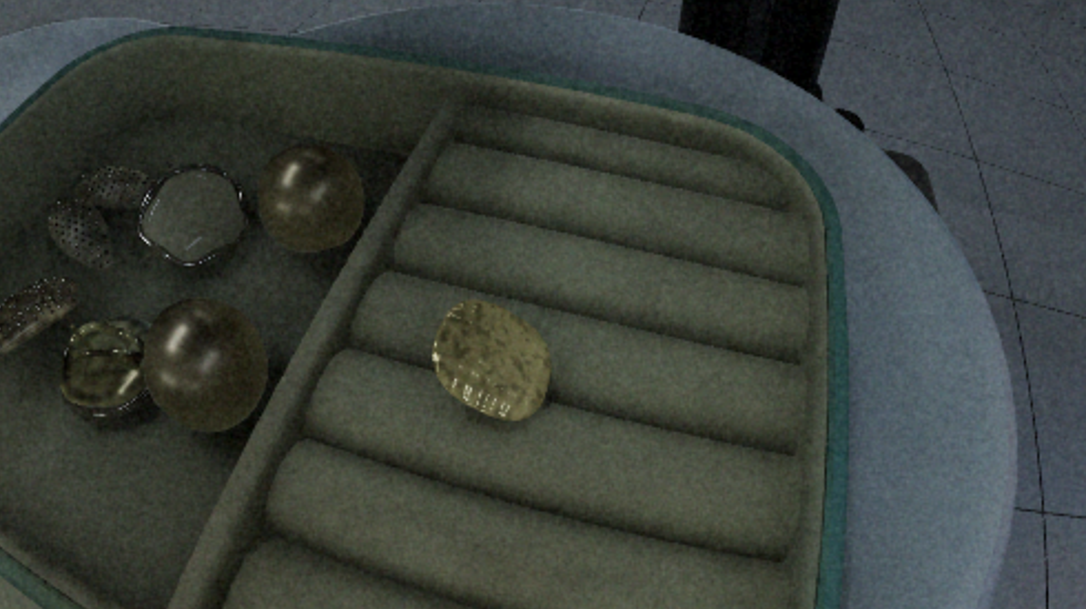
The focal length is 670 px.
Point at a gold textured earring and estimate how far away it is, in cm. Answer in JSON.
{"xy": [477, 364], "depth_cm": 7.4}
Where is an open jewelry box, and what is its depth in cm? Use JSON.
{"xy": [641, 568], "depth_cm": 6.4}
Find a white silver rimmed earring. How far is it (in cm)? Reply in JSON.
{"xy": [185, 226], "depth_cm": 10.8}
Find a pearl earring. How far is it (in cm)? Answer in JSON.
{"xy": [211, 351], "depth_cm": 8.1}
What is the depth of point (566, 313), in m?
0.088
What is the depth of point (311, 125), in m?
0.135
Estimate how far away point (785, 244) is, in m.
0.095
